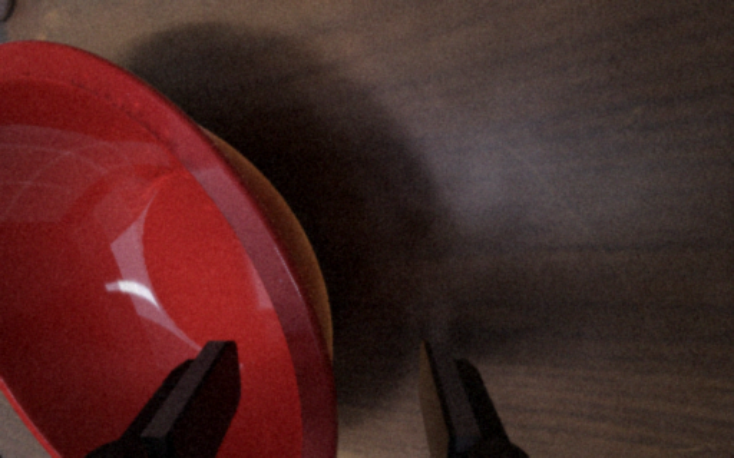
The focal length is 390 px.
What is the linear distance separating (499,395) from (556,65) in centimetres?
10.1

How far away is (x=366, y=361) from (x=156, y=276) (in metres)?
0.10

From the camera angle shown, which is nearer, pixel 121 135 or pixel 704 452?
pixel 704 452

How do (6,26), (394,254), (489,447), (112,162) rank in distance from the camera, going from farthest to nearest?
(6,26) → (112,162) → (394,254) → (489,447)

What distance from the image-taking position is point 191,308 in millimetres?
175

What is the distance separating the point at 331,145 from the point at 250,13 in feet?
0.16

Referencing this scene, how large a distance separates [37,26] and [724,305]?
260 mm

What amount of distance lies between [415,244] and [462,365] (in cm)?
3.9

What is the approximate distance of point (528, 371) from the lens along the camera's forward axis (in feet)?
0.40

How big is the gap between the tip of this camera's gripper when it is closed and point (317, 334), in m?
0.04

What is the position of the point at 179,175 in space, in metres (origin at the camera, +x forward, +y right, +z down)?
(0.153, -0.073, -0.021)

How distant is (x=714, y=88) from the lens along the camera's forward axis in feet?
0.28

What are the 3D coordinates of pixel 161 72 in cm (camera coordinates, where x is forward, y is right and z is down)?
(14.6, -7.7, -5.9)

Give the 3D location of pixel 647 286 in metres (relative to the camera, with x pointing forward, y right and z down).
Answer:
(0.102, 0.073, 0.015)

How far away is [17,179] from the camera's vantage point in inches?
5.63

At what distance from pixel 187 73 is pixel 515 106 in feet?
0.37

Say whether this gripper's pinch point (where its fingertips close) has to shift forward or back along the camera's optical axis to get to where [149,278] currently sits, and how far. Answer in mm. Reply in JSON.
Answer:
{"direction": "forward", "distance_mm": 67}

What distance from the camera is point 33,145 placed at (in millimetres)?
135

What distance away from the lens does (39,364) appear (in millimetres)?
164

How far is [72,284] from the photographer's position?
0.565 feet

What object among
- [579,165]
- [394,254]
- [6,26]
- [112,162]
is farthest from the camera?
[6,26]

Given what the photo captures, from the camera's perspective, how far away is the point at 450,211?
11.7 centimetres

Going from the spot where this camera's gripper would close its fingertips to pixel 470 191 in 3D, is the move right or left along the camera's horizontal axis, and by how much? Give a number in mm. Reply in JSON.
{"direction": "right", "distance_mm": 41}

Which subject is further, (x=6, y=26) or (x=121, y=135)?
(x=6, y=26)

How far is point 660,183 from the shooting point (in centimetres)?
9.4

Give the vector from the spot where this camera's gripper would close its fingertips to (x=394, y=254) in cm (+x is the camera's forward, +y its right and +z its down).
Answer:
(1.5, 2.0, -3.4)
